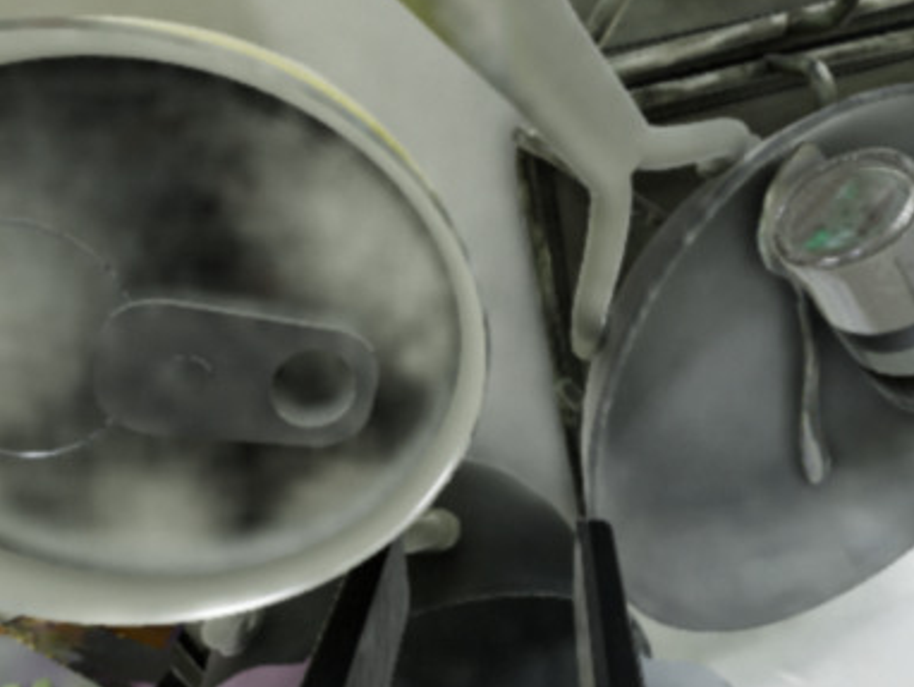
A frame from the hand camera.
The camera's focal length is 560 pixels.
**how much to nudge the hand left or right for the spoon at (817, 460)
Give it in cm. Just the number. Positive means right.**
14

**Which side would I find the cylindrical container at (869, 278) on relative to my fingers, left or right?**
right

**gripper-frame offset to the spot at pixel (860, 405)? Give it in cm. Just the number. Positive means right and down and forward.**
[16, 5, 15]

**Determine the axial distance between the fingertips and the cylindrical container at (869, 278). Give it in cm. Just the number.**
7

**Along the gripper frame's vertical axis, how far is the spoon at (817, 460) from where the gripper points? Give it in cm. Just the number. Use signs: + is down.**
7

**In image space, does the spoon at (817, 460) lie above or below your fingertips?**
above

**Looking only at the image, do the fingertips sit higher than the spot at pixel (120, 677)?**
yes

